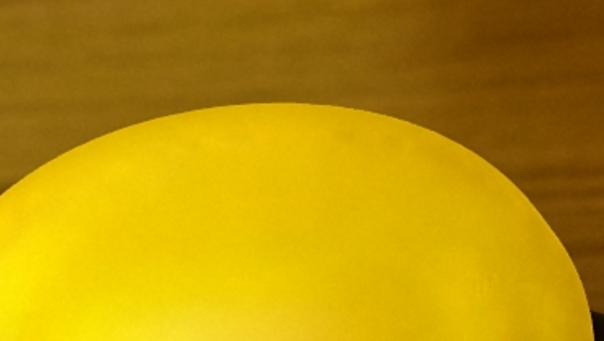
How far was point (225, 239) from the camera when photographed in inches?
3.15

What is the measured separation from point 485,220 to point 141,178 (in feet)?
0.07

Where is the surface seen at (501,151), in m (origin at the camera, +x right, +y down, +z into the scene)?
(0.025, -0.002, 0.176)

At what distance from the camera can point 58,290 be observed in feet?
0.27

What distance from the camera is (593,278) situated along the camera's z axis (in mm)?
193

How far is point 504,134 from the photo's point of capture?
6.85 inches

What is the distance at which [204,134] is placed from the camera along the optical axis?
0.286 ft

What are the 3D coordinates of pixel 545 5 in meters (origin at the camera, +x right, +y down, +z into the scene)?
(0.028, -0.019, 0.161)

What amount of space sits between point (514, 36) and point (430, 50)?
10 mm

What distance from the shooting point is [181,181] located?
84 millimetres

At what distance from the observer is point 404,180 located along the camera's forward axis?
3.43 inches

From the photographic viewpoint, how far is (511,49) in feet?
0.54

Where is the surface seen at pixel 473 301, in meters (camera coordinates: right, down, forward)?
(0.011, 0.008, 0.084)

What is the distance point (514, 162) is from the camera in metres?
0.18
